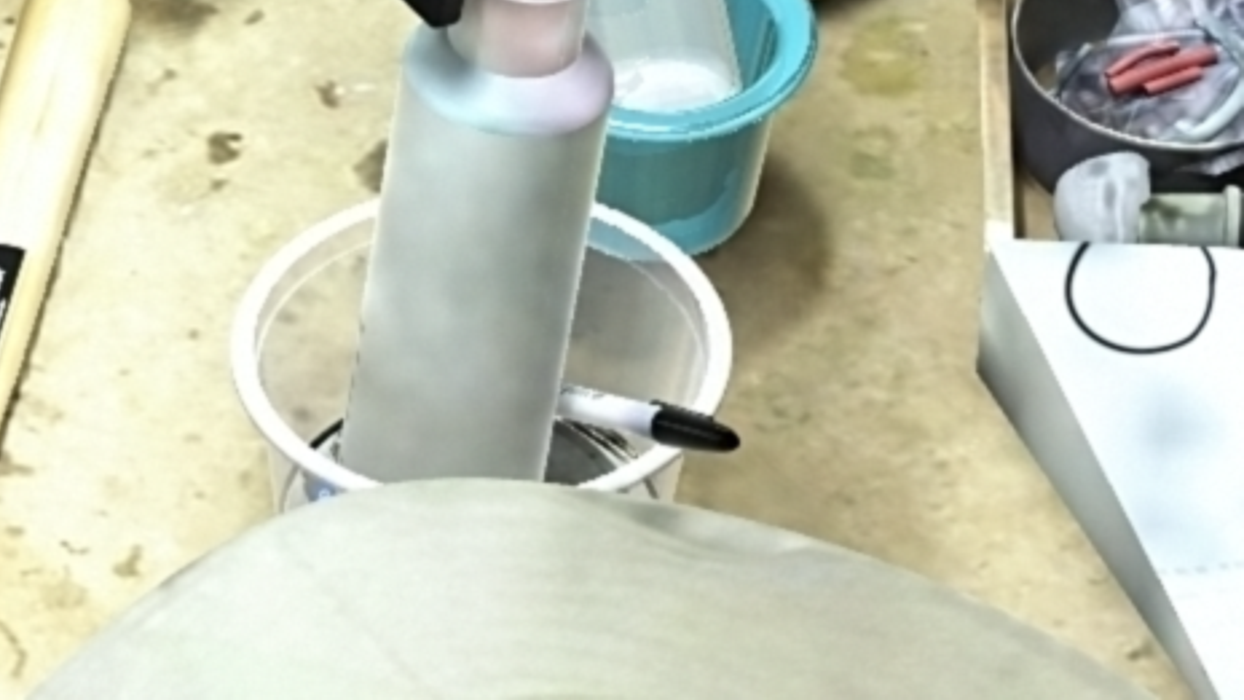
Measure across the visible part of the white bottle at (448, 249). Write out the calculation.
Real size ≈ 5.1 cm
Edge pixels: (372, 237), (581, 272)
Apparent size = √((581 - 372)² + (272 - 237)²) = 212 px
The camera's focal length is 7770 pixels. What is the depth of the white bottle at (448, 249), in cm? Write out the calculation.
Depth = focal length × real size / apparent size = 7770 × 5.1 / 212 = 186.9 cm
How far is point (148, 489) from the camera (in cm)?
196.9
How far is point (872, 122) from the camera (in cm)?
207.0
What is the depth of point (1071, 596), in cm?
193.9
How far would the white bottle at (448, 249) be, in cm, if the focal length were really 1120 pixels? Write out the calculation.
Depth = focal length × real size / apparent size = 1120 × 5.1 / 212 = 26.9 cm
